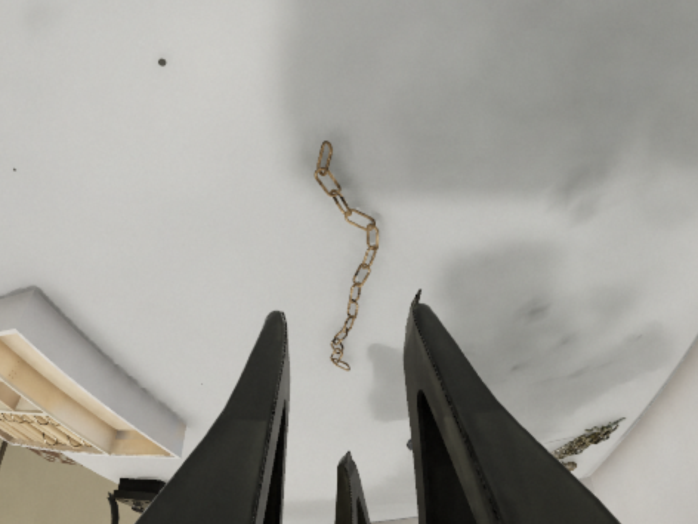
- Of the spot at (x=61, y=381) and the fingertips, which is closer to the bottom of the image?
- The spot at (x=61, y=381)
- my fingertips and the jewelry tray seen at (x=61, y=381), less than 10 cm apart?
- No
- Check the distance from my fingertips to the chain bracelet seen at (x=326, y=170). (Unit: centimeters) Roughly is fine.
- 5 cm
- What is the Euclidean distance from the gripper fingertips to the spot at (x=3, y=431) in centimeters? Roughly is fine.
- 40 cm
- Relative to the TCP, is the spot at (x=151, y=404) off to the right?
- No
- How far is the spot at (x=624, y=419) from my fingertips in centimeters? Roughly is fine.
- 39 cm
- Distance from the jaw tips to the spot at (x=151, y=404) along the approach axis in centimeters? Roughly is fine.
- 5 cm
